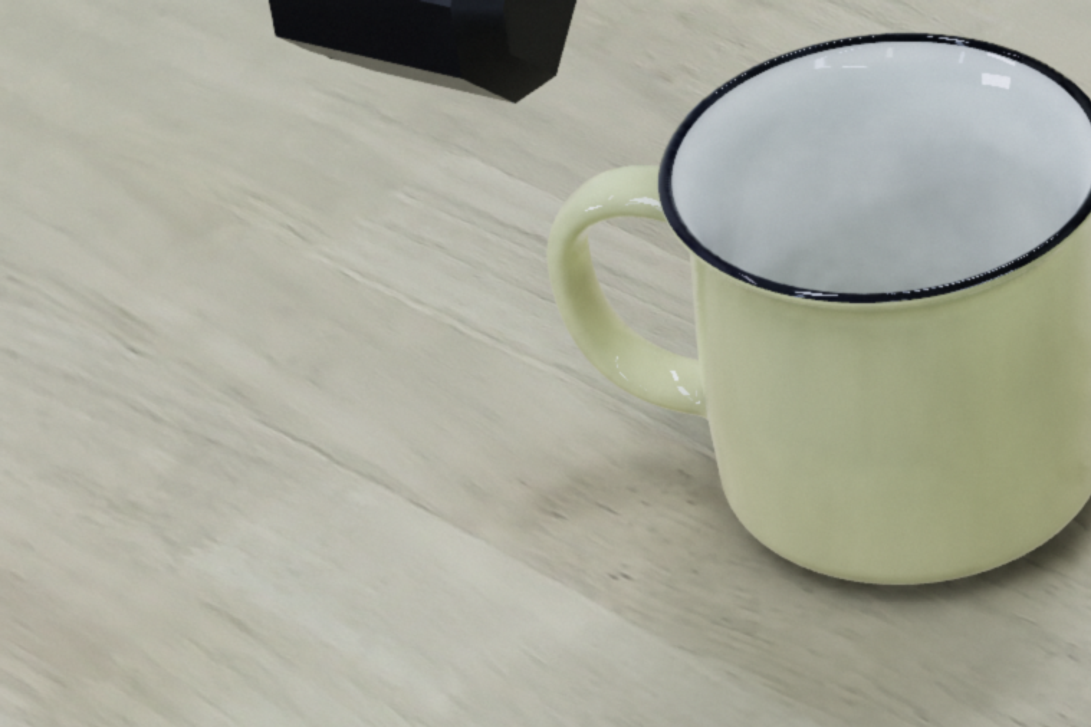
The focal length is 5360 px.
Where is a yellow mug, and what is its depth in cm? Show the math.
Location: (979, 420)
Edges: (821, 573), (833, 40)
Apparent size = sqrt((833 - 821)^2 + (573 - 40)^2) = 533 px
True size ≈ 11.7 cm
Depth = focal length * true size / apparent size = 5360 * 11.7 / 533 = 117.7 cm
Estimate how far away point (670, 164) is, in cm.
113.3
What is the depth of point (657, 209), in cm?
114.5
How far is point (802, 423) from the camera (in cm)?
112.4
